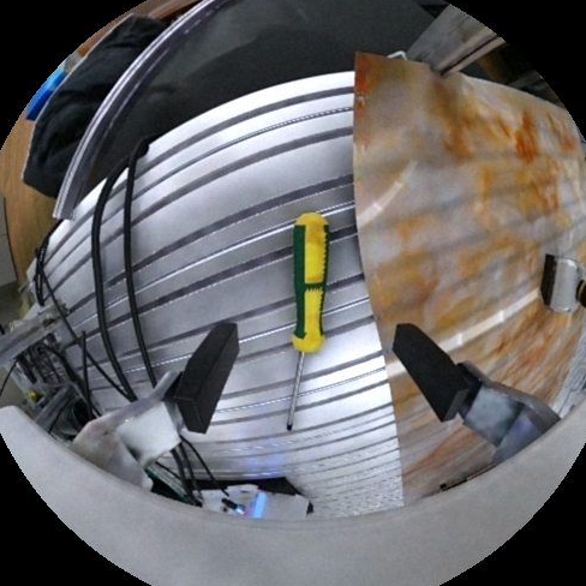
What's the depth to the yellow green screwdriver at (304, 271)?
6.0 in
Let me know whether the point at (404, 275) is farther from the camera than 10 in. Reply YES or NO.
NO
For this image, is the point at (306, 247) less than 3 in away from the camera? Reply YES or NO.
NO
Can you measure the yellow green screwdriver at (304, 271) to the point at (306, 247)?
0.7 in
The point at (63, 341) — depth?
8.2 in
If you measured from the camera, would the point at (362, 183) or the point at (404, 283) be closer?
the point at (362, 183)
